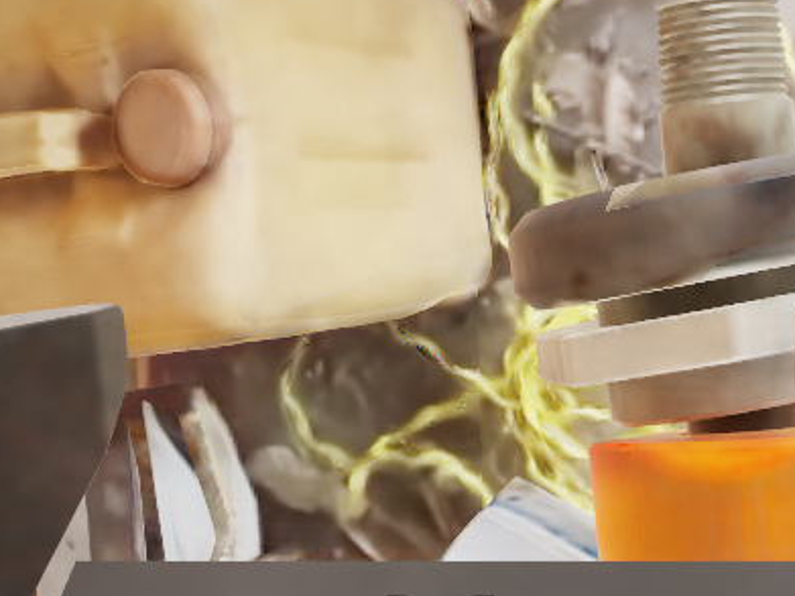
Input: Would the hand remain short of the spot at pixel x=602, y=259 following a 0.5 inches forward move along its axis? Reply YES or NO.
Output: YES
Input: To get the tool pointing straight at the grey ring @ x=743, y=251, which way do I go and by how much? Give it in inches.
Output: 1.5 inches to the right, 0.1 inches up
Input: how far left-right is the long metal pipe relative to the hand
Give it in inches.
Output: 1.5 inches to the right
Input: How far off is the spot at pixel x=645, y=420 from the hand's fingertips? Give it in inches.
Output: 2.0 inches
